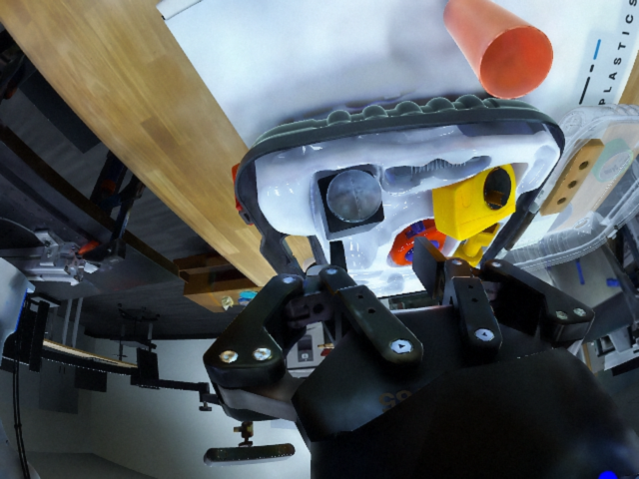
Input: Between the silver-topped black container @ x=359, y=197 and the orange cup @ x=476, y=24, what's the distance?
A) 6.4 centimetres B) 30.6 centimetres C) 18.2 centimetres D) 10.8 centimetres
Output: D)
Input: How far do you reckon the surface at x=456, y=264 is from the surface at x=468, y=98?
A) 10.2 centimetres B) 21.5 centimetres
Output: A)
Input: Let me know the depth of the orange cup @ x=476, y=24.
A) 9.0 centimetres B) 1.9 centimetres C) 3.2 centimetres D) 5.3 centimetres
Output: A)
Input: For the log: distance between the surface at x=539, y=341 and the surface at x=453, y=214?
A) 11.2 centimetres B) 19.8 centimetres C) 35.0 centimetres
Output: A)
Input: Need the camera-distance difference: the surface at x=471, y=252 minus the surface at x=539, y=341.
A) 18.5 centimetres B) 30.2 centimetres
Output: A)
Input: Between the surface at x=330, y=50 and the surface at x=157, y=186, which is nearer the lens?
A) the surface at x=330, y=50 B) the surface at x=157, y=186
Output: A)
Input: Depth of the silver-topped black container @ x=359, y=197 from the viewer?
A) 16.0 centimetres B) 55.9 centimetres C) 24.3 centimetres D) 36.9 centimetres
Output: A)
Input: the surface at x=453, y=214 vs the surface at x=456, y=264, which is further away
A) the surface at x=456, y=264 B) the surface at x=453, y=214
Output: B)
